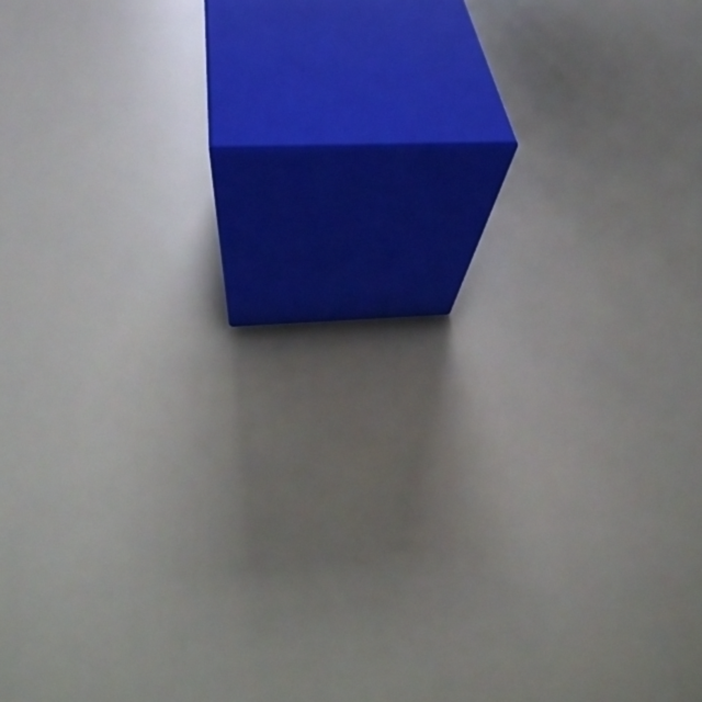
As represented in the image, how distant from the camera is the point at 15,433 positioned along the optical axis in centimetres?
14.8

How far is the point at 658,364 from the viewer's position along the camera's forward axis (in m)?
0.18

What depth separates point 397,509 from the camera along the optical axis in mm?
148

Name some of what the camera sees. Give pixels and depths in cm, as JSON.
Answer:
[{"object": "blue cube", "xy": [365, 111], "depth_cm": 12.7}]

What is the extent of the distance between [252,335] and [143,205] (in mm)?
55

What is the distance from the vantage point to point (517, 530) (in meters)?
0.15

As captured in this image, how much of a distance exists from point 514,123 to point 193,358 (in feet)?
0.46

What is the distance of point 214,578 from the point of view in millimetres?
136

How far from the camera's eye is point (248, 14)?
13.9cm

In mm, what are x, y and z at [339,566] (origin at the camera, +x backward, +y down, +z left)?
(-140, 47, 2)

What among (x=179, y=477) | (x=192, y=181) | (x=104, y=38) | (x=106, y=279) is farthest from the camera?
(x=104, y=38)

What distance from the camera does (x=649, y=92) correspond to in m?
0.24

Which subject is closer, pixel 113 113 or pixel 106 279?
pixel 106 279

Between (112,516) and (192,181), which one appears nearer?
(112,516)

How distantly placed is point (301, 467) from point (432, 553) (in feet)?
0.12

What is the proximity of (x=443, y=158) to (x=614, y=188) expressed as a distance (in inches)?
4.31

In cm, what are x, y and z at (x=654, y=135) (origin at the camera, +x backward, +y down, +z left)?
(-22.7, -7.6, -10.7)

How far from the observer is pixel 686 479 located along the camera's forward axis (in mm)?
159
